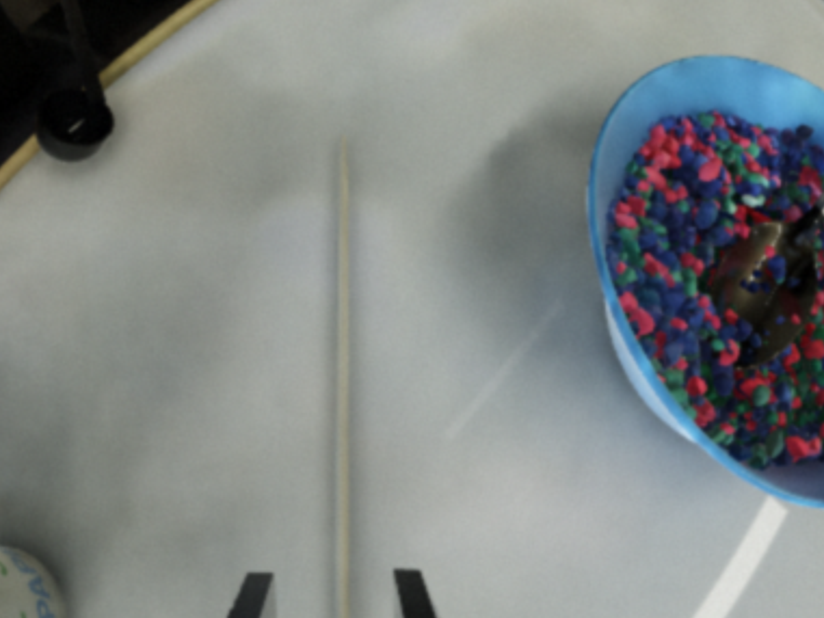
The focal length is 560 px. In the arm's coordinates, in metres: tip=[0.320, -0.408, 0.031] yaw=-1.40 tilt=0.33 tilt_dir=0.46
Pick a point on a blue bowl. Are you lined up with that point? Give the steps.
Blue bowl: pixel (736, 89)
Going straight down, the gripper lands at: (365, 576)
Gap right in the picture: about 0.163 m
Gap up in the picture: about 0.175 m
Picture right, in the arm's axes = (cos(yaw), sin(yaw)) = (cos(-1.40), sin(-1.40)) = (0.170, -0.985)
Picture up, in the arm's axes = (-sin(yaw), cos(yaw)) = (0.985, 0.170)
Move = gap right * picture right + gap up * picture up = 0.163 * (0.170, -0.985) + 0.175 * (0.985, 0.170) = (0.200, -0.131) m
New position = tip + move = (0.320, -0.408) + (0.200, -0.131) = (0.520, -0.539) m
Distance to move = sqrt(0.200^2 + (-0.131)^2) = 0.239 m
Lined up (within 0.02 m)? 0.239 >= 0.02, so no
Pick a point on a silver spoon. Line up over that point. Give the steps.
Silver spoon: pixel (796, 301)
Going straight down, the gripper lands at: (365, 576)
Gap right in the picture: about 0.173 m
Gap up in the picture: about 0.087 m
Picture right, in the arm's axes = (cos(yaw), sin(yaw)) = (cos(-1.40), sin(-1.40)) = (0.170, -0.985)
Picture up, in the arm's axes = (-sin(yaw), cos(yaw)) = (0.985, 0.170)
Move = gap right * picture right + gap up * picture up = 0.173 * (0.170, -0.985) + 0.087 * (0.985, 0.170) = (0.115, -0.156) m
New position = tip + move = (0.320, -0.408) + (0.115, -0.156) = (0.435, -0.564) m
Distance to move = sqrt(0.115^2 + (-0.156)^2) = 0.194 m
Lined up already (within 0.02 m)? 0.194 >= 0.02, so no
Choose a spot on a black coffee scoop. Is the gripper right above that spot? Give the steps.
Black coffee scoop: pixel (91, 124)
Going straight down, the gripper lands at: (365, 576)
Gap right in the picture: about -0.143 m
Gap up in the picture: about 0.214 m
Picture right, in the arm's axes = (cos(yaw), sin(yaw)) = (cos(-1.40), sin(-1.40)) = (0.170, -0.985)
Picture up, in the arm's axes = (-sin(yaw), cos(yaw)) = (0.985, 0.170)
Move = gap right * picture right + gap up * picture up = -0.143 * (0.170, -0.985) + 0.214 * (0.985, 0.170) = (0.186, 0.177) m
New position = tip + move = (0.320, -0.408) + (0.186, 0.177) = (0.506, -0.231) m
Distance to move = sqrt(0.186^2 + 0.177^2) = 0.257 m
Lined up (within 0.02 m)? 0.257 >= 0.02, so no
